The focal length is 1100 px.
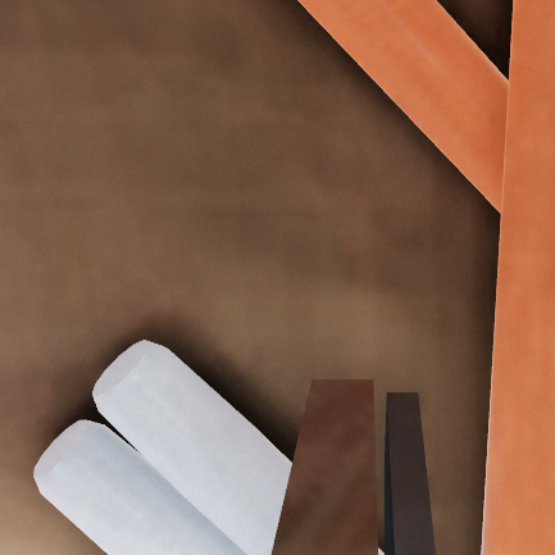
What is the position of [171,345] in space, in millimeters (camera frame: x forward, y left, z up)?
(108, 10, -7)

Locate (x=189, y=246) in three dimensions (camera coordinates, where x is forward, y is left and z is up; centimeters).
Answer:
(10.4, 0.8, 0.3)

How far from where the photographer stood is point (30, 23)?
96 millimetres

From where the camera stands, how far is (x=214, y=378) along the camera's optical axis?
110 mm

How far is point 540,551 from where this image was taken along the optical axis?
0.319ft

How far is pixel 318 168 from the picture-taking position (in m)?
0.100

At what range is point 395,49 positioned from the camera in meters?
0.087

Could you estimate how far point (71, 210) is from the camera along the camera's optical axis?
0.338 ft

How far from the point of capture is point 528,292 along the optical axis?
0.088 meters

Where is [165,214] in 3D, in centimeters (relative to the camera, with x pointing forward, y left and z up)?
(10.3, 1.0, 0.6)

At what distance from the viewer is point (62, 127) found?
100mm

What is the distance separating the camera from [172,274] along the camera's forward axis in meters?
0.105
